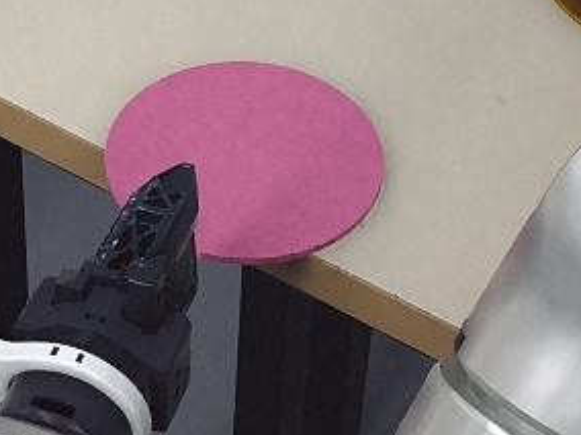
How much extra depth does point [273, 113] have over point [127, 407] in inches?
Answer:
8.2
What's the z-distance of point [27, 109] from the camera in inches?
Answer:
40.1
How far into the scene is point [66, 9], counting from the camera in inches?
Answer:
42.0
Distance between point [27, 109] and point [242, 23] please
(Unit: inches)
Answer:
4.6
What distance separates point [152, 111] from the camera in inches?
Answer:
39.9
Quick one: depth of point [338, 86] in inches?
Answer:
40.9
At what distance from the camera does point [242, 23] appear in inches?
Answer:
41.9
